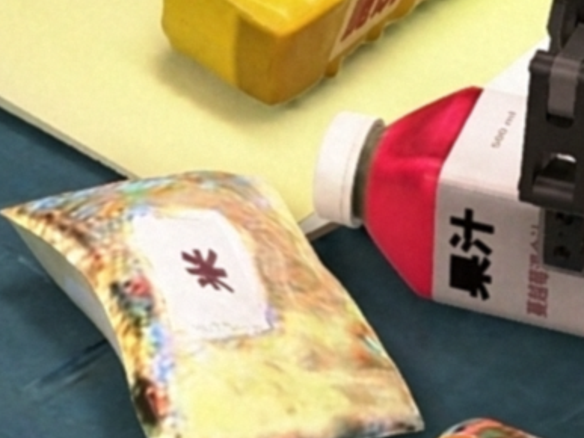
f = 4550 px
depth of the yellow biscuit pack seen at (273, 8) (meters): 1.73
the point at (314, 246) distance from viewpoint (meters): 1.70
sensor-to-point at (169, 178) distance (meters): 1.68
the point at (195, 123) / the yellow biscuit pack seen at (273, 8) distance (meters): 0.06
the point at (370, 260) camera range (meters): 1.70
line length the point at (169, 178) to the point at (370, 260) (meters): 0.08
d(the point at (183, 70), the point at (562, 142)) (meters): 0.26
